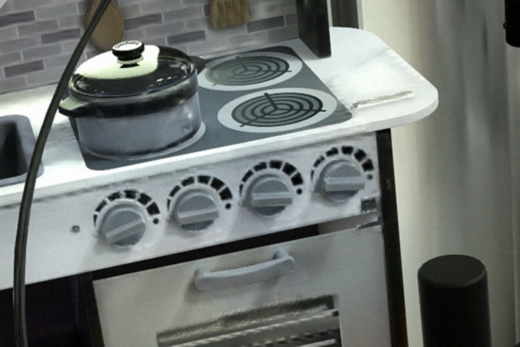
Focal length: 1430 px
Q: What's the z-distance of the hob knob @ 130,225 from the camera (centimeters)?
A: 132
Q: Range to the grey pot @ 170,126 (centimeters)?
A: 133
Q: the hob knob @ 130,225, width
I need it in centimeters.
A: 4
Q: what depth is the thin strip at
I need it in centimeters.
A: 138
